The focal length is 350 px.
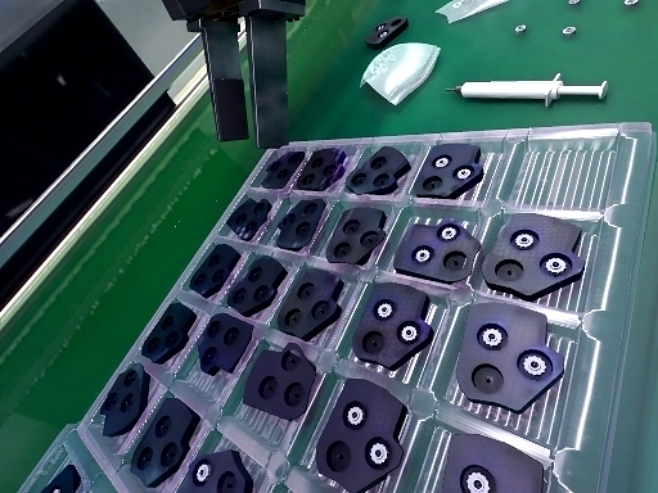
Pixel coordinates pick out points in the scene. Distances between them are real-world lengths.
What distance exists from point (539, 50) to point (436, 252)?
197mm

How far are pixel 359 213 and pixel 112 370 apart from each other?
0.254 meters

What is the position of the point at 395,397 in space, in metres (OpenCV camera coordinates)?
(0.032, 0.073, 0.169)

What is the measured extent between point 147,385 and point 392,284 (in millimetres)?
199

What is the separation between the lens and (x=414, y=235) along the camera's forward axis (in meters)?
0.217

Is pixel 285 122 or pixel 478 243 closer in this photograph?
pixel 478 243

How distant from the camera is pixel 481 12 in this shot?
34.0cm

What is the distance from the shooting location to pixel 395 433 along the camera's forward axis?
0.530 ft

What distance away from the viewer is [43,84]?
1.449ft

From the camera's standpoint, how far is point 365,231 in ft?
0.779

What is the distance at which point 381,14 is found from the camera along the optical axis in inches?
17.55

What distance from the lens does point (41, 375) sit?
0.355 meters

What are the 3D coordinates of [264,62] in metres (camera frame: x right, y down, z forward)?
(-0.047, -0.134, 0.255)

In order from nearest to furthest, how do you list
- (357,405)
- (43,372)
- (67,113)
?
(357,405), (43,372), (67,113)

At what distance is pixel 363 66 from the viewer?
0.392 metres

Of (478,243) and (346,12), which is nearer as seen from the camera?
(478,243)

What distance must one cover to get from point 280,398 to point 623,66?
29.8 centimetres
